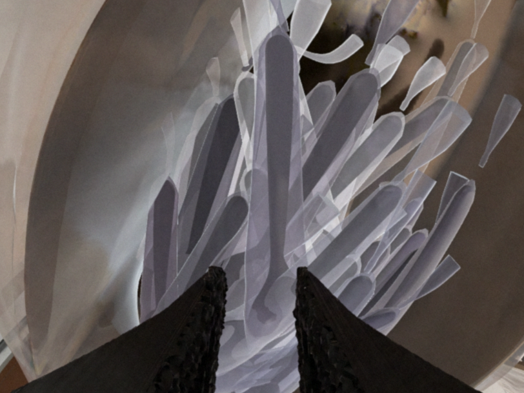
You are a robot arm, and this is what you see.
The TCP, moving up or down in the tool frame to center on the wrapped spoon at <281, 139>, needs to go 0.044 m up.
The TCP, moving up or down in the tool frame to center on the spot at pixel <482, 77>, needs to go 0.082 m up.
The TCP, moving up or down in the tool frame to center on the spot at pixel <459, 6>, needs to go 0.139 m up.
